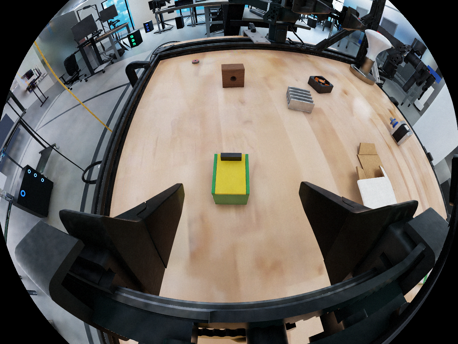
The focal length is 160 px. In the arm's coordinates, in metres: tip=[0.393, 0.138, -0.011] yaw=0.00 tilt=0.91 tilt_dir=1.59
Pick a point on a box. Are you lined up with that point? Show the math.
Box: at (234, 173)
Where the gripper would land if lowered vertically: (239, 211)
Offset right in the image ≈ -0.005 m
Offset up in the image ≈ 0.028 m
Image right, in the arm's axes = (cos(yaw), sin(yaw)) = (cos(0.00), sin(0.00)) = (1.000, 0.000)
Image up, in the arm's axes = (-sin(yaw), cos(yaw)) = (0.000, 1.000)
Move = offset right × image right + offset up × image up = -0.005 × (1.000, 0.000) + 0.028 × (0.000, 1.000) = (-0.005, 0.028) m
New position = tip + move = (0.393, 0.138) + (-0.005, 0.028) = (0.388, 0.166) m
Distance to move = √((-0.005)² + 0.028²) = 0.028 m
Lined up (within 0.02 m)? 0.028 ≥ 0.02, so no
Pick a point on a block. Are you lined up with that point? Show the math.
Block: at (229, 77)
Where the gripper would land if lowered vertically: (239, 211)
Offset right in the image ≈ -0.006 m
Offset up in the image ≈ 0.224 m
Image right, in the arm's axes = (cos(yaw), sin(yaw)) = (cos(0.00), sin(0.00)) = (1.000, 0.000)
Image up, in the arm's axes = (-sin(yaw), cos(yaw)) = (0.000, 1.000)
Move = offset right × image right + offset up × image up = -0.006 × (1.000, 0.000) + 0.224 × (0.000, 1.000) = (-0.006, 0.224) m
New position = tip + move = (0.393, 0.138) + (-0.006, 0.224) = (0.387, 0.362) m
Distance to move = √((-0.006)² + 0.224²) = 0.224 m
Lined up (within 0.02 m)? 0.224 ≥ 0.02, so no
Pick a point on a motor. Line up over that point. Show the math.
Motor: at (399, 136)
Where the gripper would land if lowered vertically: (239, 211)
Offset right in the image ≈ 0.355 m
Offset up in the image ≈ 0.112 m
Image right, in the arm's axes = (cos(yaw), sin(yaw)) = (cos(0.00), sin(0.00)) = (1.000, 0.000)
Image up, in the arm's axes = (-sin(yaw), cos(yaw)) = (0.000, 1.000)
Move = offset right × image right + offset up × image up = 0.355 × (1.000, 0.000) + 0.112 × (0.000, 1.000) = (0.355, 0.112) m
New position = tip + move = (0.393, 0.138) + (0.355, 0.112) = (0.748, 0.250) m
Distance to move = √(0.355² + 0.112²) = 0.372 m
Lined up before moving (within 0.02 m)? 0.372 ≥ 0.02, so no
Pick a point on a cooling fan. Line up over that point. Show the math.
Cooling fan: at (325, 86)
Where the gripper would land if lowered vertically: (239, 211)
Offset right in the image ≈ 0.188 m
Offset up in the image ≈ 0.227 m
Image right, in the arm's axes = (cos(yaw), sin(yaw)) = (cos(0.00), sin(0.00)) = (1.000, 0.000)
Image up, in the arm's axes = (-sin(yaw), cos(yaw)) = (0.000, 1.000)
Move = offset right × image right + offset up × image up = 0.188 × (1.000, 0.000) + 0.227 × (0.000, 1.000) = (0.188, 0.227) m
New position = tip + move = (0.393, 0.138) + (0.188, 0.227) = (0.581, 0.365) m
Distance to move = √(0.188² + 0.227²) = 0.295 m
Lined up before moving (within 0.02 m)? 0.295 ≥ 0.02, so no
